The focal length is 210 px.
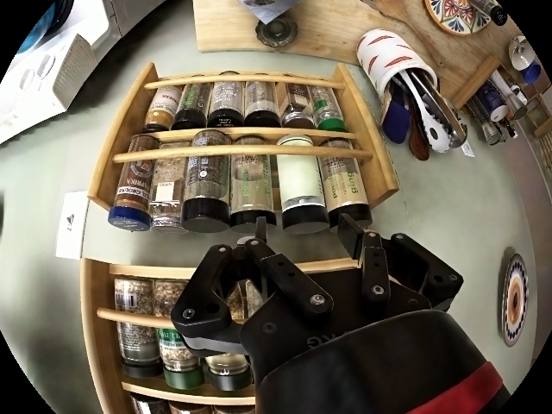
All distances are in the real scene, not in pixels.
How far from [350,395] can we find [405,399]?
1.1 cm

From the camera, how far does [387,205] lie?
0.30m

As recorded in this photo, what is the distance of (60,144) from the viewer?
0.26 m

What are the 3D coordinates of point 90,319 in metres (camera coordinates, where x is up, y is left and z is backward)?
(-0.100, 0.164, -0.112)

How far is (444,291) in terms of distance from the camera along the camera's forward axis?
0.237 feet

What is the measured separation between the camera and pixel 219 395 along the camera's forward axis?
13.5cm

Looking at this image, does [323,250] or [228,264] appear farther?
[323,250]

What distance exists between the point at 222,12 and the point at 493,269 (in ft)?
2.80

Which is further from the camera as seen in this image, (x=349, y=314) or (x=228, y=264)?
(x=228, y=264)

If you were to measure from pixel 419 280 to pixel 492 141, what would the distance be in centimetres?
75.1

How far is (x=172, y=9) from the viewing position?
0.54m

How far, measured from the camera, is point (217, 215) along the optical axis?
0.18 meters

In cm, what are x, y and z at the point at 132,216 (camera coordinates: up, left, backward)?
(-0.9, 13.7, -16.5)

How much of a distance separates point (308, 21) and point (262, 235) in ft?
1.58

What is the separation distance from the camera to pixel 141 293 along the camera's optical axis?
15.9 cm

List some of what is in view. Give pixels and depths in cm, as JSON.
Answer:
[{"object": "wooden spice shelf", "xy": [367, 134], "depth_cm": 22.2}]

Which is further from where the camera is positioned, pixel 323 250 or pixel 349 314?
pixel 323 250

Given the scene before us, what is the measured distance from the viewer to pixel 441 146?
1.093 ft
